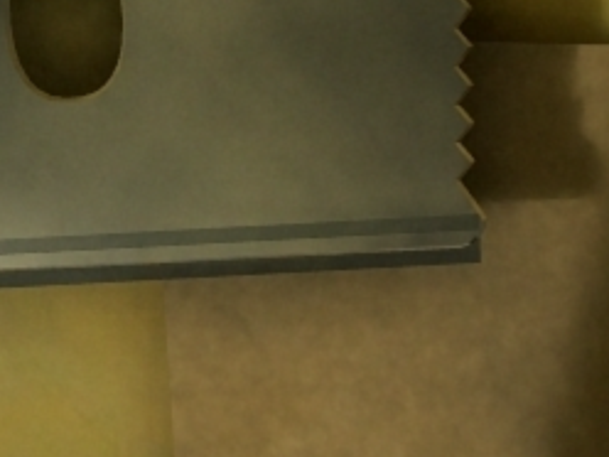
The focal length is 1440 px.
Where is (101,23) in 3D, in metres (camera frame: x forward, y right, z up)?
(0.142, -0.019, 0.020)

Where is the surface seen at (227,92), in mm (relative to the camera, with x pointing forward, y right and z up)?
(120, -6, 11)

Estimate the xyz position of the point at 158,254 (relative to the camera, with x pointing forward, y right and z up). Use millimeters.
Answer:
(121, -12, -2)

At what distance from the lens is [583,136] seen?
0.136 m

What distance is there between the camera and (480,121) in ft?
0.446

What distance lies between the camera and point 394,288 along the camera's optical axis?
0.139 metres

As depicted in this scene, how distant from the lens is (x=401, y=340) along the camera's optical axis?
140 millimetres

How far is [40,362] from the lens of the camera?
0.488ft

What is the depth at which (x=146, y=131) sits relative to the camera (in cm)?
12.1

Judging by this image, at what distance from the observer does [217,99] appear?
120 mm

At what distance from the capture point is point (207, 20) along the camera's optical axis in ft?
0.394

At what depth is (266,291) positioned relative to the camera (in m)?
0.141
